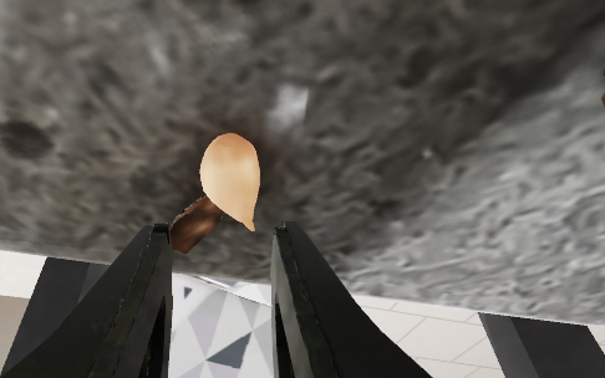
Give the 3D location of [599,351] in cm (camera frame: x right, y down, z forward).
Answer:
(23.0, 13.0, 38.9)

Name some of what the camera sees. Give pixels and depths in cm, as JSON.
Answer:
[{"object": "garlic clove", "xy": [224, 162], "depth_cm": 9.7}]

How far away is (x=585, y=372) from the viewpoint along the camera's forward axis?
0.38 meters

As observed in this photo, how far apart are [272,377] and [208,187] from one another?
73.4cm

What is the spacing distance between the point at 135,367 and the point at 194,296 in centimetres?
67.3

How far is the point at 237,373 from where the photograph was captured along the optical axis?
0.72 meters

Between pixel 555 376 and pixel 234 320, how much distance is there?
1.572ft

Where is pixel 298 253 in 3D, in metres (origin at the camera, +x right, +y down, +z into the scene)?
(-0.001, 0.011, 0.076)

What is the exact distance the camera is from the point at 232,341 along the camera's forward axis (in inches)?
28.50

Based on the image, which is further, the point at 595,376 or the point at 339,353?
the point at 595,376

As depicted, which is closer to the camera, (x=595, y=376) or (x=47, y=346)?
(x=47, y=346)

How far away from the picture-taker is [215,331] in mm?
709

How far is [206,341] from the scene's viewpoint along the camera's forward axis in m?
0.70

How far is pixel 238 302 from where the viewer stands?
0.74 metres

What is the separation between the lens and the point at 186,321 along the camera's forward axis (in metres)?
0.68

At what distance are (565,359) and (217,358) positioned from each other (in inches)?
19.54

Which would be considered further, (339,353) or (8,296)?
(8,296)

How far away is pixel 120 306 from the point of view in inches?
2.25
